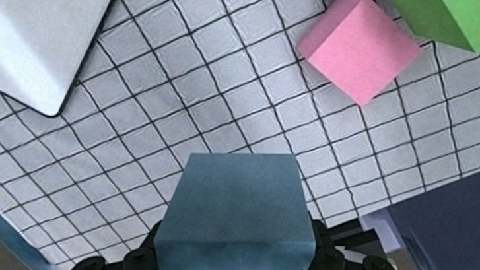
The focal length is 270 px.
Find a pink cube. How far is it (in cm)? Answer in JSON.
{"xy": [376, 47], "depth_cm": 22.9}
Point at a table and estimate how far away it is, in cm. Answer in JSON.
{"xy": [14, 239], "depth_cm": 40.6}
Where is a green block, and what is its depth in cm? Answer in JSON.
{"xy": [461, 2], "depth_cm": 15.1}
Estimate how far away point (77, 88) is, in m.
0.318
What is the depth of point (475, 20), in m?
0.154
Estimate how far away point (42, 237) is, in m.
0.402
